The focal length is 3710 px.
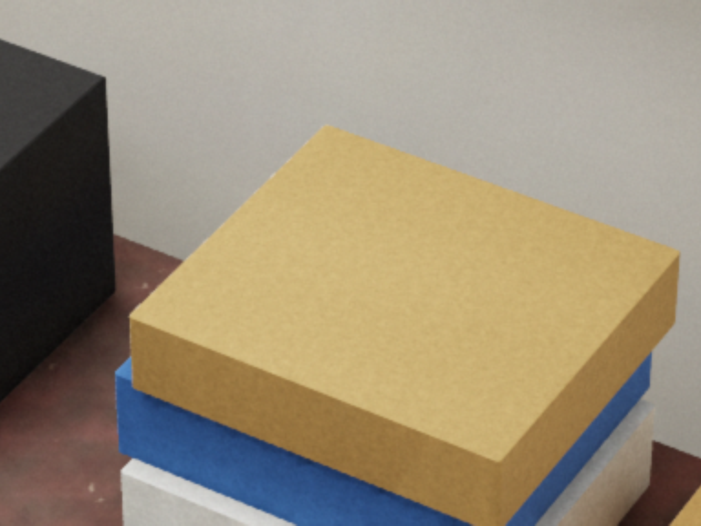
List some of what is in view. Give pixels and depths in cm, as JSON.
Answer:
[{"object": "tan box", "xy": [398, 273], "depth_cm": 167.6}]

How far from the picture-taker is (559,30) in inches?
77.02

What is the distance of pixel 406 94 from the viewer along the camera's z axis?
6.617ft

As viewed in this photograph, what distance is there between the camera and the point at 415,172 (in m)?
1.735

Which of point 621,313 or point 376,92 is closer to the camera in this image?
point 621,313

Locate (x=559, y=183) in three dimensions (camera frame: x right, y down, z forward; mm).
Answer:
(114, -43, 2018)

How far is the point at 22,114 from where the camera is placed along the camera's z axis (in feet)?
5.841

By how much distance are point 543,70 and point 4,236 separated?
0.350m

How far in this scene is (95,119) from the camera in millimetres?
1810

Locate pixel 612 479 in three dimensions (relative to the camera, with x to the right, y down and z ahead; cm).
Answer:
(12.2, 10.0, 172.4)

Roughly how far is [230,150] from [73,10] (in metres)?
0.118

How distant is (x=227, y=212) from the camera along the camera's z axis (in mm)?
2112

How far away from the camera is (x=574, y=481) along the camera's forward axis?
66.98 inches

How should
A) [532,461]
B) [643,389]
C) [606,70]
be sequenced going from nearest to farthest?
1. [532,461]
2. [643,389]
3. [606,70]

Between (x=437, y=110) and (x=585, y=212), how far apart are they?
9.8 cm

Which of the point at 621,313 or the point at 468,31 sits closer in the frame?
the point at 621,313

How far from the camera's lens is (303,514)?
166.9 centimetres

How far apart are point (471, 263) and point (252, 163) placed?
42.1 cm
